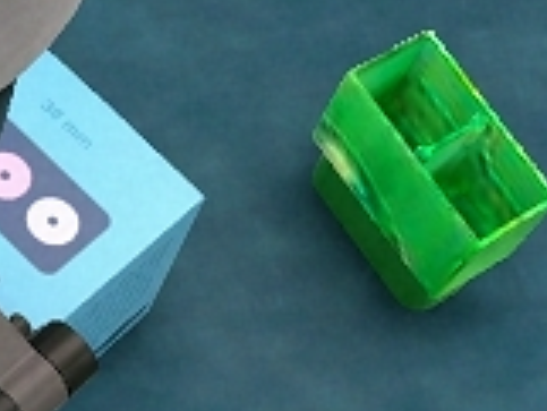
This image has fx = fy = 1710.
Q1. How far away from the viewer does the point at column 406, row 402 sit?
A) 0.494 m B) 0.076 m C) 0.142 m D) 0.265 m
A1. A

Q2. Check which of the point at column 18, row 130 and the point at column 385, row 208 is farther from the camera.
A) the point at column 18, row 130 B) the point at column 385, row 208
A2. B

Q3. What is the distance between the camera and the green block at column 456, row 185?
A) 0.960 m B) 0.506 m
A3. B

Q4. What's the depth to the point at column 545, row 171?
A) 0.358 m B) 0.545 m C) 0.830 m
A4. B

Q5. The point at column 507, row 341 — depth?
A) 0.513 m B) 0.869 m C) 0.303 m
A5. A

